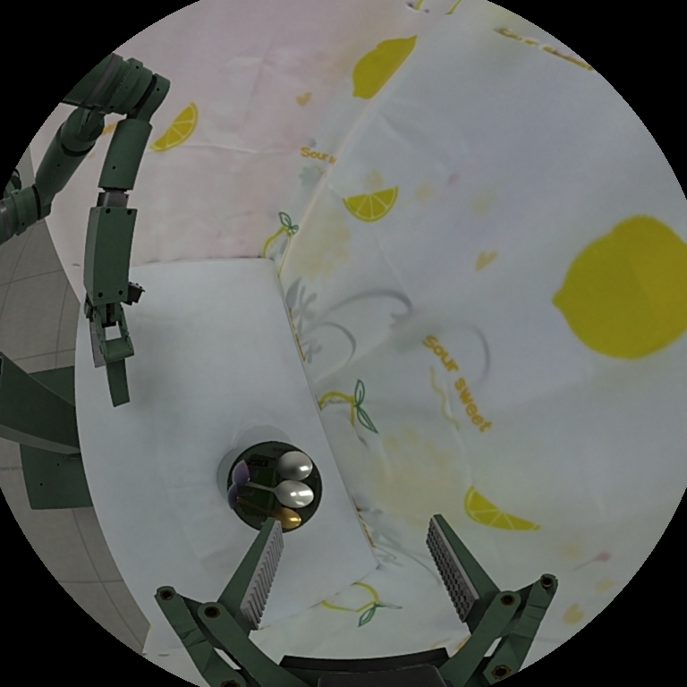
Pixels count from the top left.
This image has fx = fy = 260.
### distance camera point <473, 603>
Report lengths in mm. Say it as you would aloud.
Fifty-four millimetres

### Does the camera see point <103, 265> from a shorter distance than the silver spoon located at <293, 464>?
Yes

### What distance is the gold spoon located at <286, 518> from the camera at? Report lengths in mm. Say it as you would aloud.
Two hundred sixty-seven millimetres

